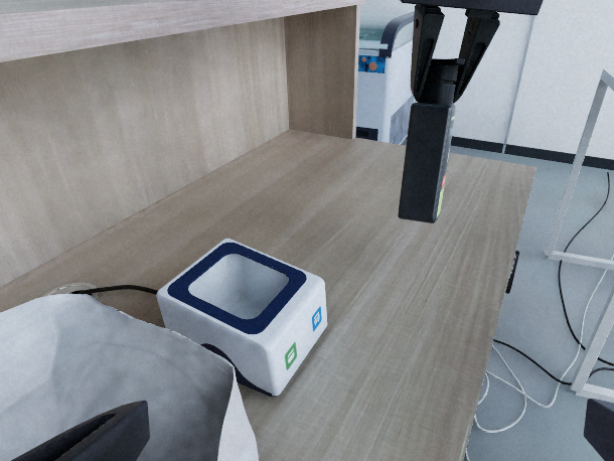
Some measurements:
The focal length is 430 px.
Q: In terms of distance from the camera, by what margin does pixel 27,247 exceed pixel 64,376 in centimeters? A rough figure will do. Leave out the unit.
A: 17
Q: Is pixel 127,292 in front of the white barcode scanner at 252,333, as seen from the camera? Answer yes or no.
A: no
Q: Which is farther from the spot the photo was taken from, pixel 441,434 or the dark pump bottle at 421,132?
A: dark pump bottle at 421,132
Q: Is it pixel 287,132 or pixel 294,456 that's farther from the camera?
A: pixel 287,132
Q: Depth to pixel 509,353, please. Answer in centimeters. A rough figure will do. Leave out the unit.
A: 132
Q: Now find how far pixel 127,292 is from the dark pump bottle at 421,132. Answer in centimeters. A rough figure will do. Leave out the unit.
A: 34
